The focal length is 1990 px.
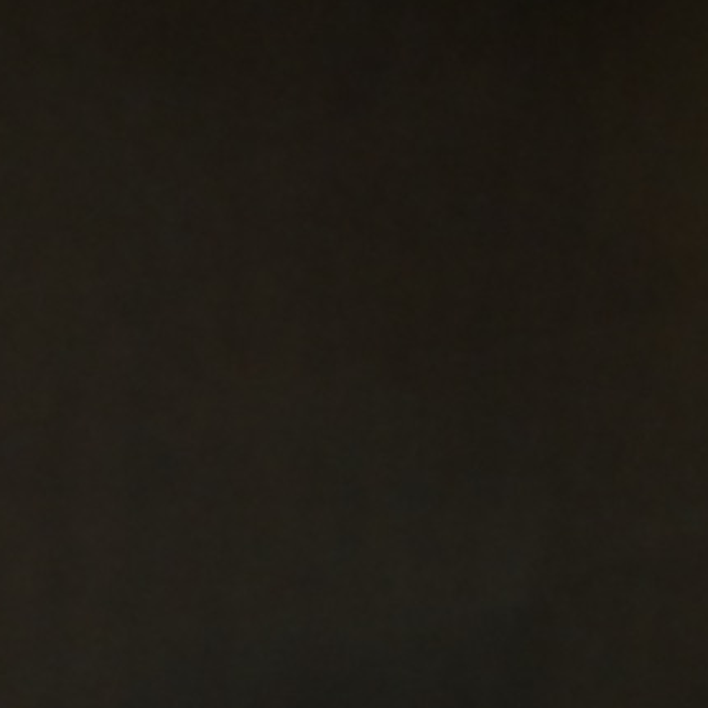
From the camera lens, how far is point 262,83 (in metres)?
0.247

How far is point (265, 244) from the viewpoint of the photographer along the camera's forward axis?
9.91 inches

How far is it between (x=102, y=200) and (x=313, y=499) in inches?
1.86

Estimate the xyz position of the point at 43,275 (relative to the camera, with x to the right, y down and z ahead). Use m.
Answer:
(-0.039, -0.010, 0.253)

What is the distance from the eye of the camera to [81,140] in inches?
9.80

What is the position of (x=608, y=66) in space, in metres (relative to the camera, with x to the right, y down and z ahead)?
(0.032, -0.036, 0.245)

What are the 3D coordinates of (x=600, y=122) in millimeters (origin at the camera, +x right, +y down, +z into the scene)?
(31, -29, 247)

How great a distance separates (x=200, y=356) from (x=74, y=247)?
0.068 feet

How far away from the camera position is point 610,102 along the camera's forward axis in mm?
246

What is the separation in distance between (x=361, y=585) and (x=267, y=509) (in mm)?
16

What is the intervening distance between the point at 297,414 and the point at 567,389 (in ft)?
0.114

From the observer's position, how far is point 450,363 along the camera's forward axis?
255 mm

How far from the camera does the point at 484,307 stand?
0.831 feet

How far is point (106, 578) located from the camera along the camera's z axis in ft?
0.864

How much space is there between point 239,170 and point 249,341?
0.022 metres

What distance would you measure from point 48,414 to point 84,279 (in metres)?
0.018

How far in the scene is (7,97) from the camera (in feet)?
0.813

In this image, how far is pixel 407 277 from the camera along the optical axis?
9.94 inches
